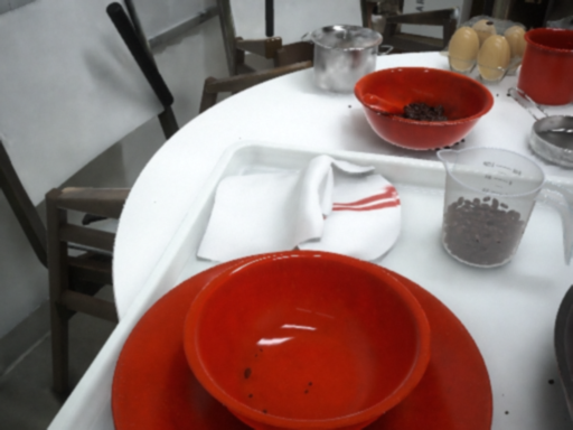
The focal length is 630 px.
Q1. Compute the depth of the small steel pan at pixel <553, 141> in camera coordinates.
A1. 76.9 cm.

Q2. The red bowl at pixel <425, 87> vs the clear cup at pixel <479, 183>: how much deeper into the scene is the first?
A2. 22.3 cm.

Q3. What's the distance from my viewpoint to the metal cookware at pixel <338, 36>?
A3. 87.7 cm.

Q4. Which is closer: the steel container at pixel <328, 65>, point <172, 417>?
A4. Point <172, 417>.

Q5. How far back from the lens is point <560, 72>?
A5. 82.3 cm.

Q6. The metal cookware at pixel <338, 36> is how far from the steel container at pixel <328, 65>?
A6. 4.8 cm.

